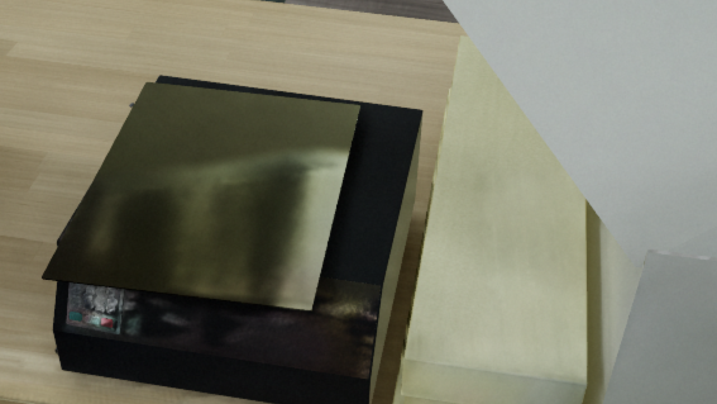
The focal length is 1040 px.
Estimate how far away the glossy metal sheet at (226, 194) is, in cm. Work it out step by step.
Physical size ≈ 24.7 cm
Endpoints: (93, 179), (336, 208)
Size in pixels = √((336 - 93)² + (208 - 179)²) = 245 px
Distance from the camera = focal length · physical size / size in pixels = 1040 · 24.7 / 245 = 104.8 cm
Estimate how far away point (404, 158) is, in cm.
112.8
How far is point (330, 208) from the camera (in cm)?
103.3
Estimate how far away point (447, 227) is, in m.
1.043
